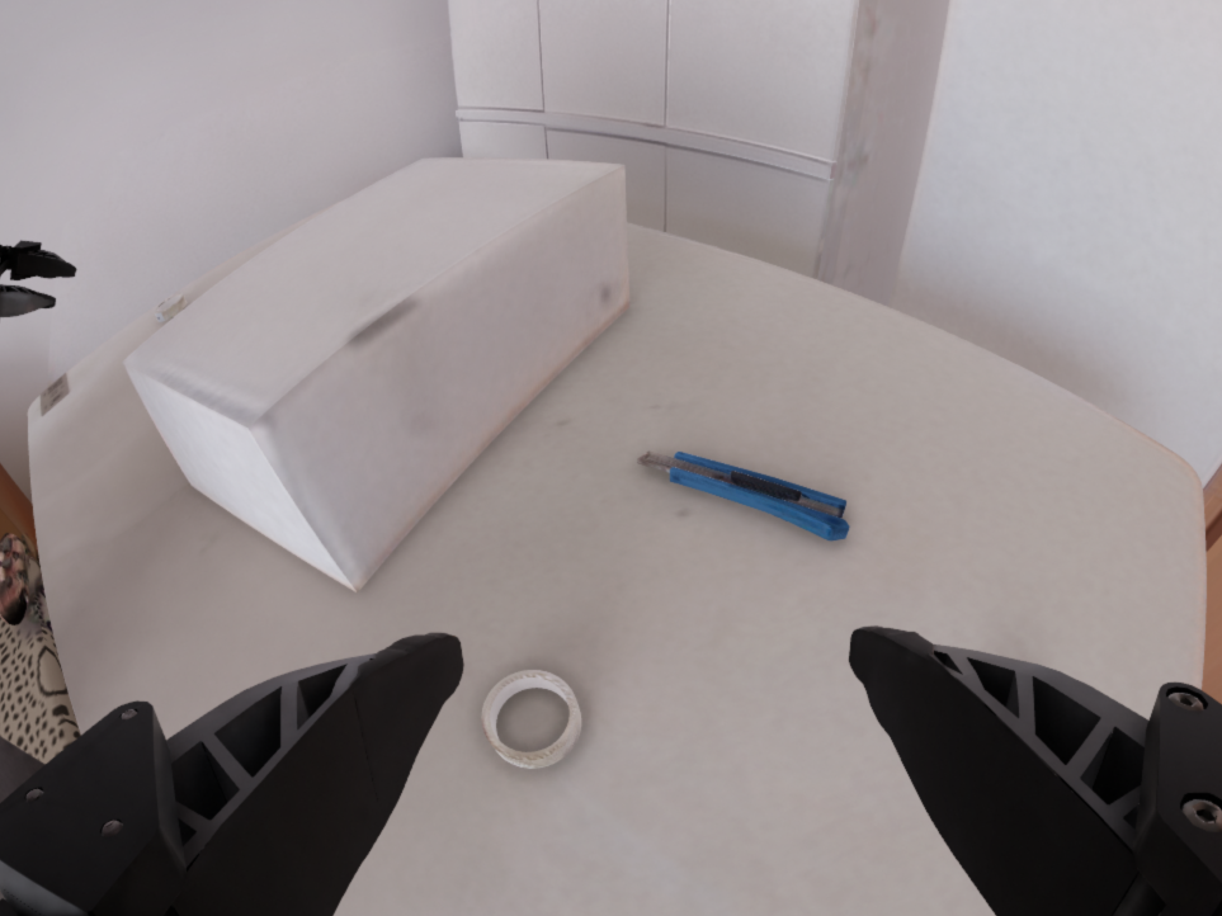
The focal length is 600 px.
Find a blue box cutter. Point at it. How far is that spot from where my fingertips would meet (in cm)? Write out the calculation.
Where the fingertips would meet: pixel (645, 675), depth ≈ 11.8 cm
Blue box cutter: pixel (794, 505), depth ≈ 33.8 cm
Forward = object depth − fingertip depth = 33.8 − 11.8 = 22.0 cm
Right of the fingertips ≈ 7.4 cm
Down from the fingertips ≈ -4.5 cm
Total distance = √(forward² + right² + down²) = √(22.0² + 7.4² + (-4.5)²) = 23.6 cm
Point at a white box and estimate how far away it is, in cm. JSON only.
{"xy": [386, 288], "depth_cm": 27.9}
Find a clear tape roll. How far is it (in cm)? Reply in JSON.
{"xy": [571, 735], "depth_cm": 25.1}
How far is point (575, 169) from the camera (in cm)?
39.7
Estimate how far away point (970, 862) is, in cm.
6.8
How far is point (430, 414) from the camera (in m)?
0.32
